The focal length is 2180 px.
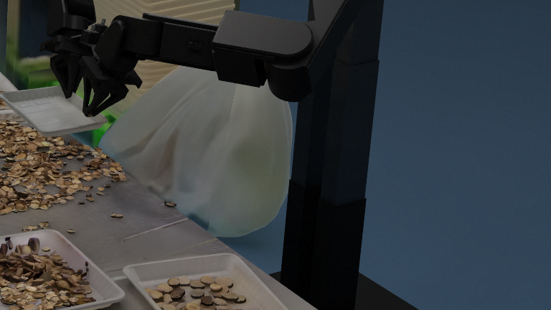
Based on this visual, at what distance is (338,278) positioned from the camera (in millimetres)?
4296

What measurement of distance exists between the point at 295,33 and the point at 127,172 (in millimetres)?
1869

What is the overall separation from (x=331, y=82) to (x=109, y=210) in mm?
606

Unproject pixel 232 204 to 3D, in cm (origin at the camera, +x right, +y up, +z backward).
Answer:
(-10.4, -12.0, -530.7)

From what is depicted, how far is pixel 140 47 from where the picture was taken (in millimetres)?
3702

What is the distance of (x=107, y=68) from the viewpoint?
12.378 ft

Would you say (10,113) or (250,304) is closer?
(250,304)

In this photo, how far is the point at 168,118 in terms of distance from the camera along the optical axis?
527.5 centimetres

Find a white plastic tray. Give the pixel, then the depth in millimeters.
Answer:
[54, 110], 3926 millimeters

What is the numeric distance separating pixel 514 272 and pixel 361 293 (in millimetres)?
845

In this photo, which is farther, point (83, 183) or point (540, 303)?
point (540, 303)

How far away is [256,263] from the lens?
17.485 feet

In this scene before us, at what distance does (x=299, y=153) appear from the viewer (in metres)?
4.279

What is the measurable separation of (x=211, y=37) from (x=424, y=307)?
1691 millimetres

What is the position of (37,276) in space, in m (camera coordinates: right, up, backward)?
(-0.379, -0.194, -3.473)

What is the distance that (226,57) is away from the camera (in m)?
3.622

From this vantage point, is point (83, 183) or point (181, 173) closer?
point (83, 183)

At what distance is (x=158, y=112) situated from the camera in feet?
17.539
